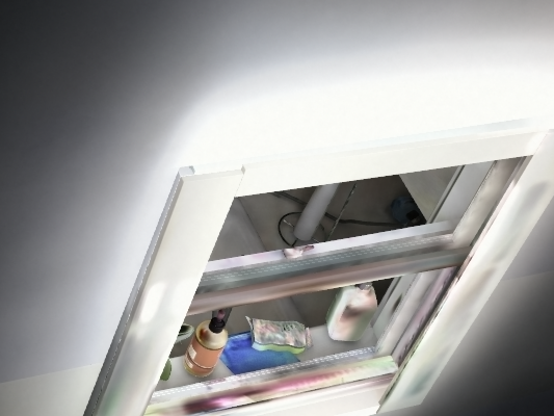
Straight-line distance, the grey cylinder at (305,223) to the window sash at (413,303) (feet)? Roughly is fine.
2 feet.
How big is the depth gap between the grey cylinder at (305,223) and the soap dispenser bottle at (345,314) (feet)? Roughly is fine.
2 feet.
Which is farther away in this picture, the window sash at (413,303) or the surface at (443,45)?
The window sash at (413,303).
